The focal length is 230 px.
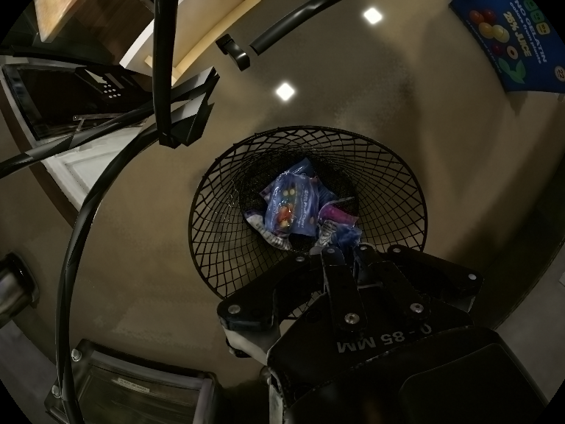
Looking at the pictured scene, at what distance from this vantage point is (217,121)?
0.777ft

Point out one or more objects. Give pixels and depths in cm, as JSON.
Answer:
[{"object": "snack pack", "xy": [340, 224], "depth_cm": 12.7}, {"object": "black wire basket", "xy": [296, 128], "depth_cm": 14.1}]

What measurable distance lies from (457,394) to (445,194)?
332mm

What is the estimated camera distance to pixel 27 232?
289 millimetres

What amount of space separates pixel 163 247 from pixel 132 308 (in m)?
0.189

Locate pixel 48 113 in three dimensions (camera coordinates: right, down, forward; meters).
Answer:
(-0.720, -0.302, 0.374)

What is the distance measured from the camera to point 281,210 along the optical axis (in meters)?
0.238

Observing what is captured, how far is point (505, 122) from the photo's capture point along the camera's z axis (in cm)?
22.4

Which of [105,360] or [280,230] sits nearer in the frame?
[280,230]

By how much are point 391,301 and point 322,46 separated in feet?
0.844

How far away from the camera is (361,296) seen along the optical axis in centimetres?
8.8

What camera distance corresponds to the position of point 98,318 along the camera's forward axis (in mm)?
368

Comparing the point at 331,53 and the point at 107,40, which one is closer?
the point at 331,53

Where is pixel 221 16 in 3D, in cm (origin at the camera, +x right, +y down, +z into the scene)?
(-11.7, -37.7, 31.0)

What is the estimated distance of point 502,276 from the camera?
0.956 feet

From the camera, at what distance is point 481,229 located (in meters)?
0.293

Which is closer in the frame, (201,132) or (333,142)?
(201,132)

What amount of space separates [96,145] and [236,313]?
2.263ft
